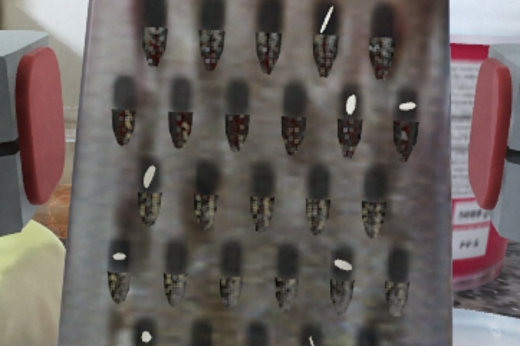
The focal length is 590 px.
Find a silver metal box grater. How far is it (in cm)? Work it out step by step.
Position in the image: (214, 244)
Opposite edges: (72, 178), (451, 178)
Size in pixels = 451 − 72 = 379 px
True size ≈ 7.0 cm
Distance from the camera = focal length × true size / size in pixels = 590 × 7.0 / 379 = 10.9 cm
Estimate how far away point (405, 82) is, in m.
0.109
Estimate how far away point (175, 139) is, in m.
0.109
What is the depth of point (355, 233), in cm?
11.1
